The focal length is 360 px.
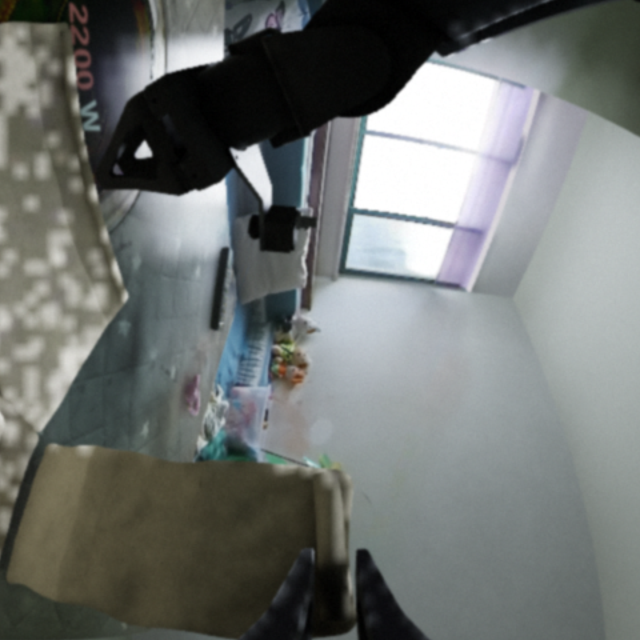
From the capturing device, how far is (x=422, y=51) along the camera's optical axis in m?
0.130

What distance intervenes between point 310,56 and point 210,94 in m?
0.058

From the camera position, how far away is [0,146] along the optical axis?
12.4cm

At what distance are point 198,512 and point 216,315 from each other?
20.61 inches

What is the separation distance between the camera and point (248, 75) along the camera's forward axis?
148mm

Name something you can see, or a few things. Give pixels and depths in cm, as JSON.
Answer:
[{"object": "black remote control", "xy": [220, 292], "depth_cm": 61.7}]

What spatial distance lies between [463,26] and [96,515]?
271 millimetres

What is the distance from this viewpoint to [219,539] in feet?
0.353

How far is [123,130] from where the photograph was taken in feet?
0.541

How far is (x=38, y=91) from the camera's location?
0.136 meters

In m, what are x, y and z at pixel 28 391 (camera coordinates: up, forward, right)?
(-0.048, 0.178, -0.193)

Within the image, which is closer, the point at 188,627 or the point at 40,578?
the point at 188,627

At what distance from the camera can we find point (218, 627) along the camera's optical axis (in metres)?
0.084

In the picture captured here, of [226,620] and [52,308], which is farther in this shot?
[52,308]

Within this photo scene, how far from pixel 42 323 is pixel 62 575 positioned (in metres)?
0.158

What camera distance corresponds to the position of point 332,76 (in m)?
0.138

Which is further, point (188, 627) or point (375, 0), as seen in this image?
point (375, 0)

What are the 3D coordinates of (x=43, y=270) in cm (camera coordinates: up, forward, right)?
(3.2, 18.7, -18.6)
